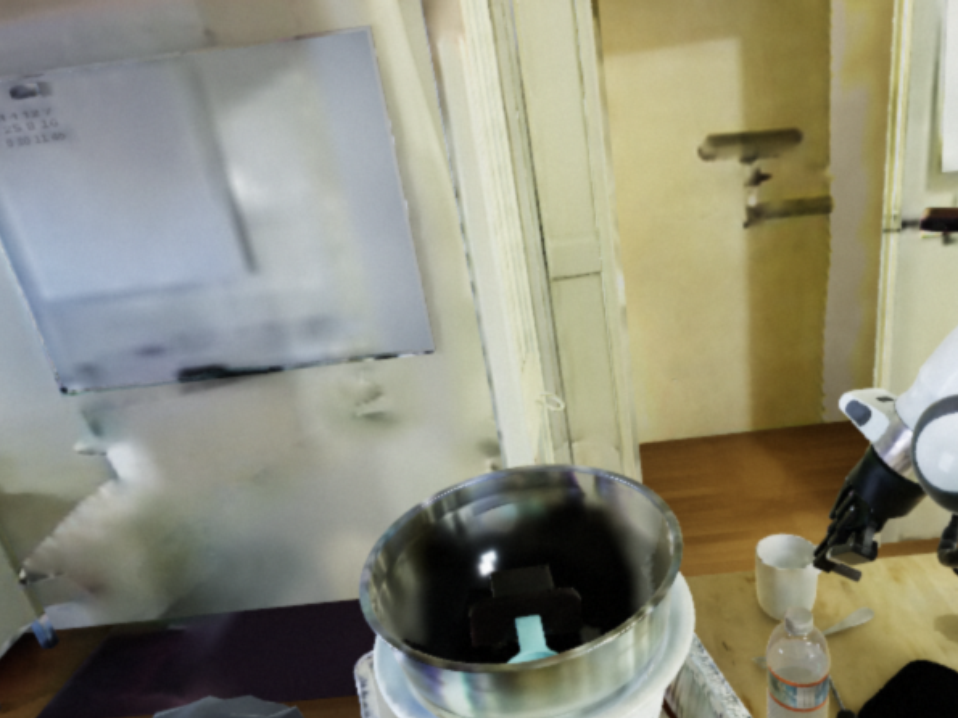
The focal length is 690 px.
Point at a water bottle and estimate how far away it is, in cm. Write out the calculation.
Pixel: (807, 680)
Edge pixels: (766, 697), (829, 697)
Size in the image = 829 - 766 = 63 px
Real size ≈ 6.4 cm
Depth = focal length × real size / size in the image = 690 × 6.4 / 63 = 70.1 cm
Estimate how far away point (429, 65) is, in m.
1.900
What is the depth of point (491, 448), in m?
2.355
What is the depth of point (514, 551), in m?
0.686
